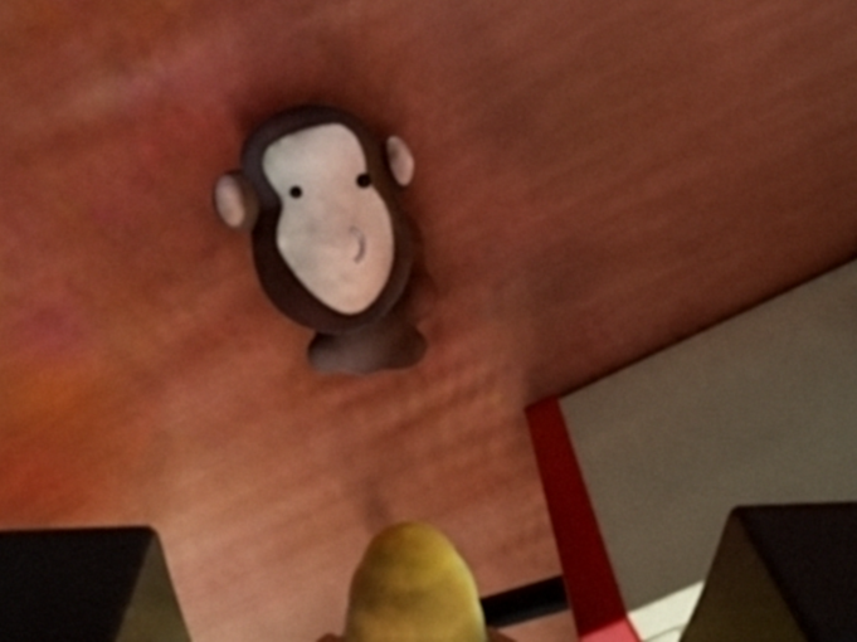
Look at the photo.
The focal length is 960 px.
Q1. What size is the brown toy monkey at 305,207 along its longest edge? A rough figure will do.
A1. 6 centimeters.

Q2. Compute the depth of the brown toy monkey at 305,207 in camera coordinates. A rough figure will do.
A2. 19 centimeters.

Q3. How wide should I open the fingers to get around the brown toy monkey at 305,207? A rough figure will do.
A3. 3 centimeters.

